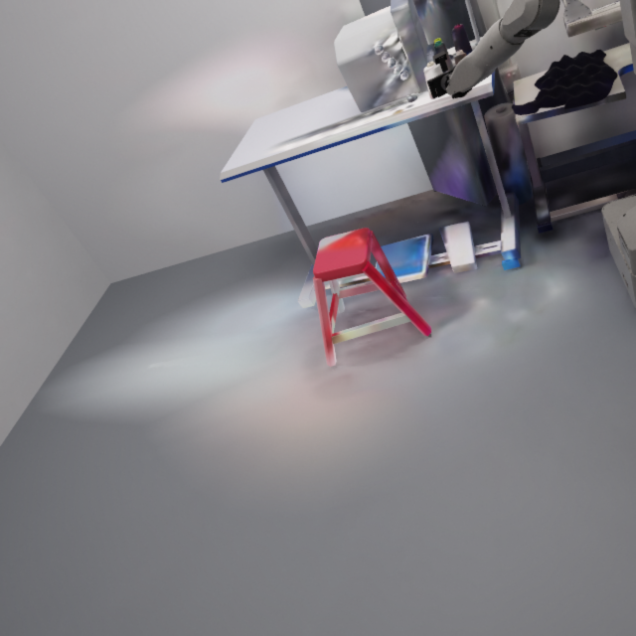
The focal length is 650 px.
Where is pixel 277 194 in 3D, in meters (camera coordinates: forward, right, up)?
(3.199, -0.199, 0.610)

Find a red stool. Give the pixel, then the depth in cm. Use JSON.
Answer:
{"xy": [356, 255], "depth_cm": 262.0}

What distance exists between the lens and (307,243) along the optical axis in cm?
337.8

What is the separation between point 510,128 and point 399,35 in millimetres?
812

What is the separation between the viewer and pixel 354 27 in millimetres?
2566

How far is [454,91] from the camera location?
85.27 inches

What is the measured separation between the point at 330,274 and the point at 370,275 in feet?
0.552

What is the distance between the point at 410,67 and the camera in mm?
2507

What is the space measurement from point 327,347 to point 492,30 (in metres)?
1.405

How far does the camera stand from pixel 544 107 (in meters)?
2.734

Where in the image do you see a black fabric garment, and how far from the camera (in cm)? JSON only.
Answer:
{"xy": [586, 73], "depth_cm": 274.9}

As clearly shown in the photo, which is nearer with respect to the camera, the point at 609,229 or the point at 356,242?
the point at 609,229

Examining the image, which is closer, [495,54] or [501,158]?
[495,54]

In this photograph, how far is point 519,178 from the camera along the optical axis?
3.123 m

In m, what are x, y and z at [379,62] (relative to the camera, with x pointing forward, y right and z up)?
(2.499, 0.236, 0.986)

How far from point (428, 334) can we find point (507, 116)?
42.75 inches

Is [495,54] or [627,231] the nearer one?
[495,54]

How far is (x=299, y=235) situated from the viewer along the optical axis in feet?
10.941

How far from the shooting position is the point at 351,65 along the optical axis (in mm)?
2525
